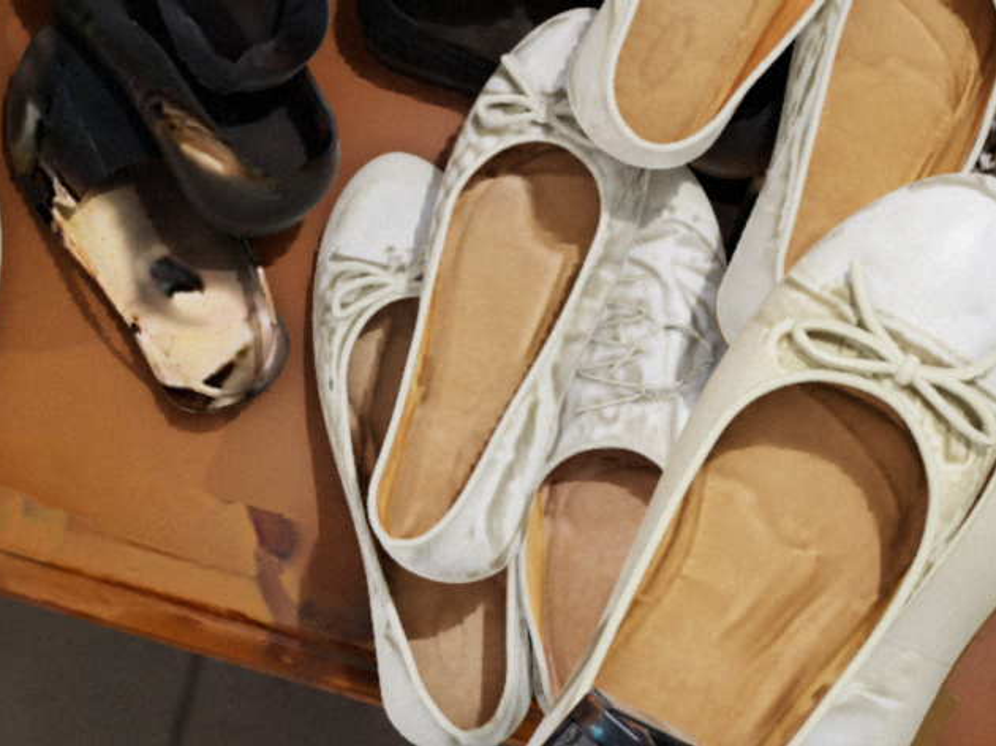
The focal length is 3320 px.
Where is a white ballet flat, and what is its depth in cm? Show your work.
Position in the image: (430, 500)
Edges: (425, 265), (597, 322)
Apparent size = √((597 - 425)² + (322 - 265)²) = 181 px
True size ≈ 7.2 cm
Depth = focal length × true size / apparent size = 3320 × 7.2 / 181 = 132.1 cm
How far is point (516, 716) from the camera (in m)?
1.328
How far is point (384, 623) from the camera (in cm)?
133.3
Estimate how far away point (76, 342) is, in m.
1.392
